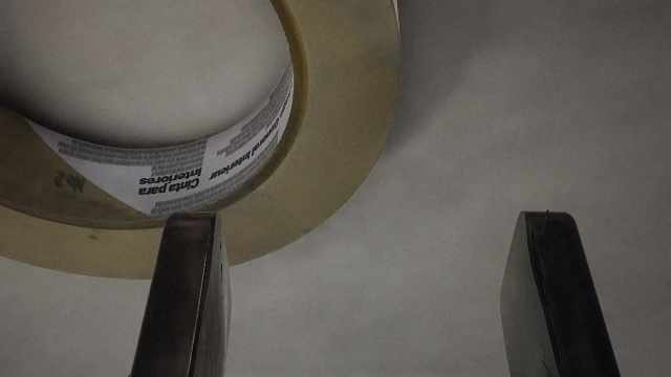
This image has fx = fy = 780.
The spot at pixel (500, 56) lies to the gripper's right.
Compared with the jaws, the spot at pixel (617, 324) is off to the right.
To be in line with the spot at pixel (235, 170), the fingertips should slide 2.5 cm to the left.
The distance from the camera to the spot at pixel (617, 324) comes out to 23.4 cm.
